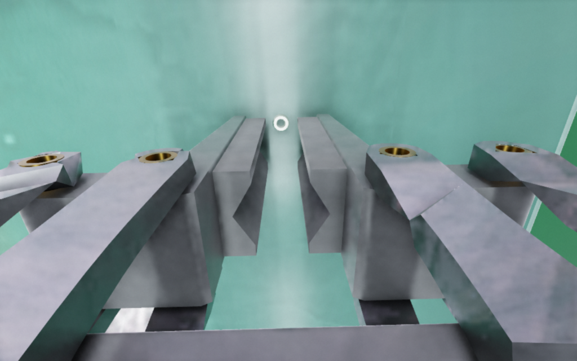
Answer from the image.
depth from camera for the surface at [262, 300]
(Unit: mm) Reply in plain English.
The surface at [262, 300] sits about 151 mm away.
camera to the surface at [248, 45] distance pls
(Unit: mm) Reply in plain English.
It's about 100 mm away.
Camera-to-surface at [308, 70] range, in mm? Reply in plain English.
Its depth is about 104 mm.
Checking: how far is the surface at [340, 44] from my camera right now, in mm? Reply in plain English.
100 mm from the camera.
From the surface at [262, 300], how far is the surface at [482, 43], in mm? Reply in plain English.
Roughly 151 mm.
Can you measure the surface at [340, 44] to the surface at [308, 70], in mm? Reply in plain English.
Roughly 14 mm.
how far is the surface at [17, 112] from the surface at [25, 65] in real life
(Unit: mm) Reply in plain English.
19 mm
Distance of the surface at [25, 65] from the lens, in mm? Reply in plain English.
Its depth is about 101 mm.
